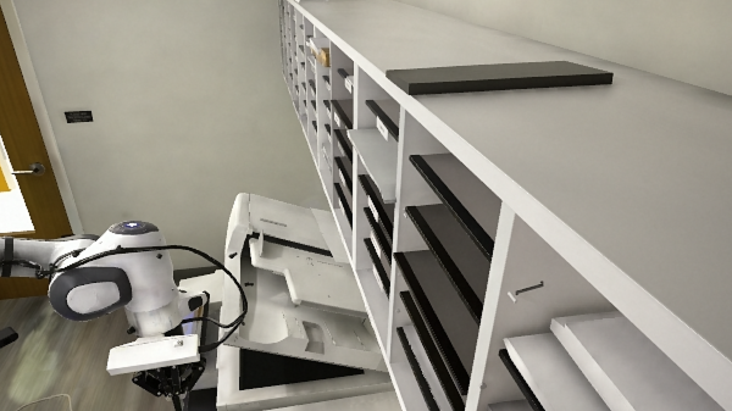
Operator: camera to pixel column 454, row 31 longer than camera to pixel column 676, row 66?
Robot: Yes
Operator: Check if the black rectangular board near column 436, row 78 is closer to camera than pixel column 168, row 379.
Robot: Yes
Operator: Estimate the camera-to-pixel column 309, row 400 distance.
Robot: 114.1 cm
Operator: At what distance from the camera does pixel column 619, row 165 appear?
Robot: 34.7 cm
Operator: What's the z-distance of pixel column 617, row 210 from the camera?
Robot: 28.6 cm
